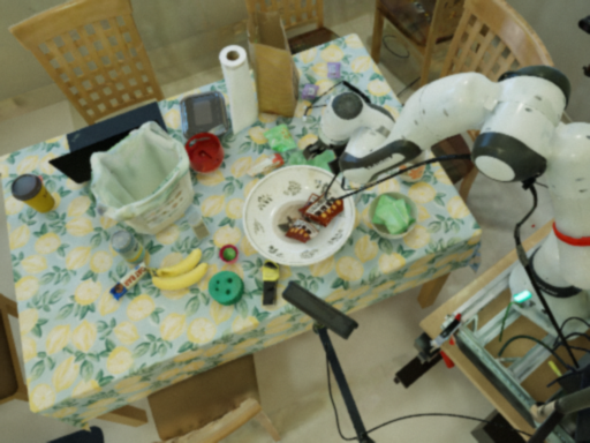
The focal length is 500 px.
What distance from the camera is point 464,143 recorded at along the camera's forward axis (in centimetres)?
196.6

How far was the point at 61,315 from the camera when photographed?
1.449m

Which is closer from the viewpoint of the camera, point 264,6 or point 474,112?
point 474,112

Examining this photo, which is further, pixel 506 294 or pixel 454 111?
pixel 506 294

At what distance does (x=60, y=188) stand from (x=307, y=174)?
82.3 cm

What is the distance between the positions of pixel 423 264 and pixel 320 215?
0.349 meters

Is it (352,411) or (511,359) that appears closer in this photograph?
(352,411)

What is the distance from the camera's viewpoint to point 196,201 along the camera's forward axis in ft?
5.207

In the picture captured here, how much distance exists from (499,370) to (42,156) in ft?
5.179

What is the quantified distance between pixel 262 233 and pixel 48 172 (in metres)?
0.785

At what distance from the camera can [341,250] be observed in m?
1.471

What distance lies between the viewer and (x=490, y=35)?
5.509ft

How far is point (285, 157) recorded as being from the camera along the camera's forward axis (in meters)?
1.636

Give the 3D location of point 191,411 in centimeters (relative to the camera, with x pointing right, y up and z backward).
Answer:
(-32.2, -59.1, -155.3)

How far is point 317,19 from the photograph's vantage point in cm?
227.3

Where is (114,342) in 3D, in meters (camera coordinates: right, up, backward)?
(-0.507, -0.339, -1.401)

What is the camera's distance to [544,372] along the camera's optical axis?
126.8 centimetres

